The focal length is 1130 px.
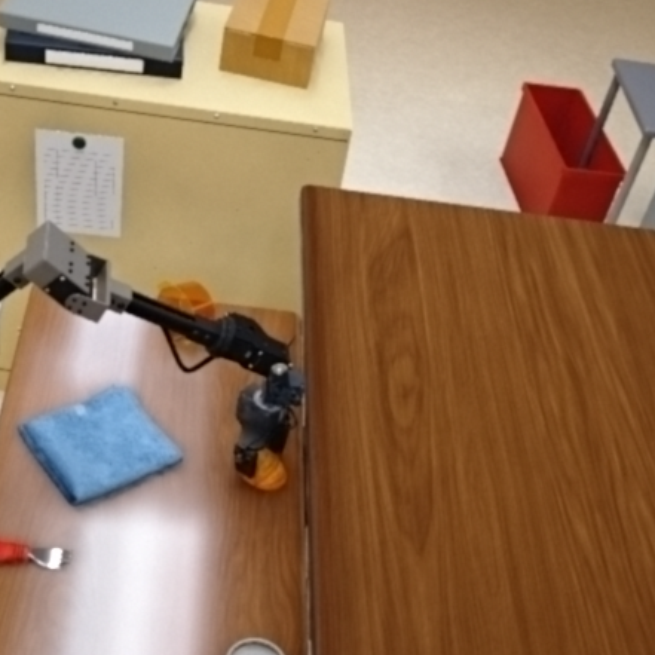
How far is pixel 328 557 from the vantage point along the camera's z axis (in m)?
1.21

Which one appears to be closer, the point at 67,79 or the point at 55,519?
the point at 55,519

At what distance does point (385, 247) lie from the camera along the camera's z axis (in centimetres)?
164.2

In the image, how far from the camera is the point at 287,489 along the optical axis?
55.43 inches

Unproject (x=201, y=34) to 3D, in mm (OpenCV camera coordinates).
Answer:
(-231, -535, 2079)

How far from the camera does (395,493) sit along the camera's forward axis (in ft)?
4.24

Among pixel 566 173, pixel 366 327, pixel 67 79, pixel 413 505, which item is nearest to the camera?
pixel 413 505

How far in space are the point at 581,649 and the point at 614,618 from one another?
0.06m

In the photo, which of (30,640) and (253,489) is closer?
(30,640)

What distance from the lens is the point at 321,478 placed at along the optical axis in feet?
4.22

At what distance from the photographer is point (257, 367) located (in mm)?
1291

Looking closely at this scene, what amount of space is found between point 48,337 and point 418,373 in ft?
1.65

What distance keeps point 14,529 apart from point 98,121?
840 millimetres

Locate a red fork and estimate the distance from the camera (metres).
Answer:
(52, 554), 1.268 metres

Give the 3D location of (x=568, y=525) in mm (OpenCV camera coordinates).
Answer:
(275, 226, 1304)

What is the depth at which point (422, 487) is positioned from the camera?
4.283 feet

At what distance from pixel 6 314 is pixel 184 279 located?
35.8 cm

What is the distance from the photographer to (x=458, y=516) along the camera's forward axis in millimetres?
1283

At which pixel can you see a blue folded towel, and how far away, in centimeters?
[82, 462], 135.7 centimeters
